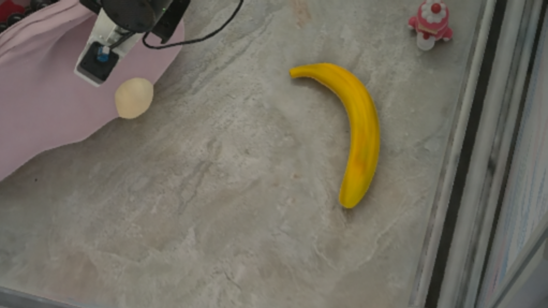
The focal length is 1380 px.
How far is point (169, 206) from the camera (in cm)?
157.8
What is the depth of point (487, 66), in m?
1.679
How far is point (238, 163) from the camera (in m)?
1.581
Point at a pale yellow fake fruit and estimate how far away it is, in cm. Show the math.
Position in the image: (137, 102)
Endpoints: (114, 98), (152, 98)
Size in pixels = 152 − 114 = 38 px
Real size ≈ 4.5 cm
Depth = focal length × real size ÷ size in pixels = 1380 × 4.5 ÷ 38 = 163.4 cm
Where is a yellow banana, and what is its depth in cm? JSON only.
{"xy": [349, 90], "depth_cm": 155.4}
